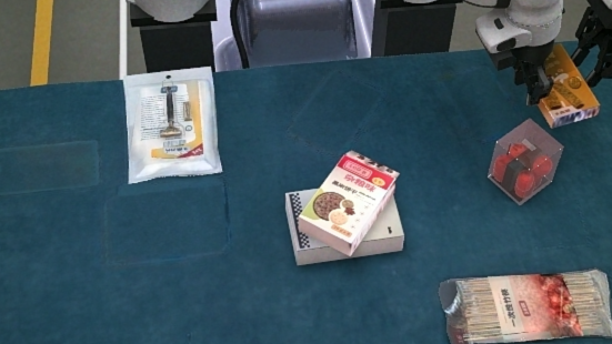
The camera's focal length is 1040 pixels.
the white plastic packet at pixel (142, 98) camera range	1.95 m.
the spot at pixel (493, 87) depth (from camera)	1.98 m.
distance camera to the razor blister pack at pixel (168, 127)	1.89 m.
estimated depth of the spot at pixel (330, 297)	1.71 m.
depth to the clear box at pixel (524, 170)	1.75 m.
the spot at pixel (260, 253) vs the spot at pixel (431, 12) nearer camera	The spot at pixel (260, 253).
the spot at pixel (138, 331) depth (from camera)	1.67 m.
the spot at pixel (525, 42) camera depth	1.61 m.
